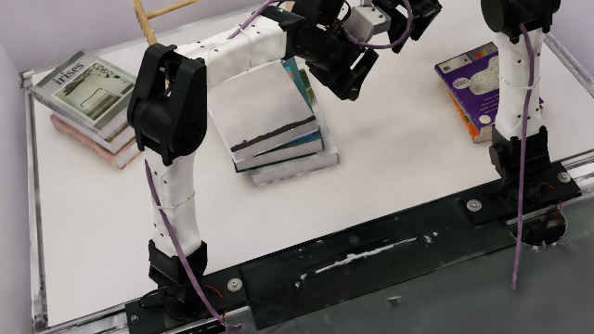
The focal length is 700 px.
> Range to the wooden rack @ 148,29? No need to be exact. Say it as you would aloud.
One hundred forty centimetres
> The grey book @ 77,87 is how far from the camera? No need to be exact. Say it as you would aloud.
One hundred forty-two centimetres
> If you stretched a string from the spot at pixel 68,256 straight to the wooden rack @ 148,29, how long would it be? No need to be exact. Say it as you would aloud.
Forty-seven centimetres
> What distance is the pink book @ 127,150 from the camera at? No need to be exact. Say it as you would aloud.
One hundred forty-one centimetres
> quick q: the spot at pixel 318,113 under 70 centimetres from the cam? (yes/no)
No
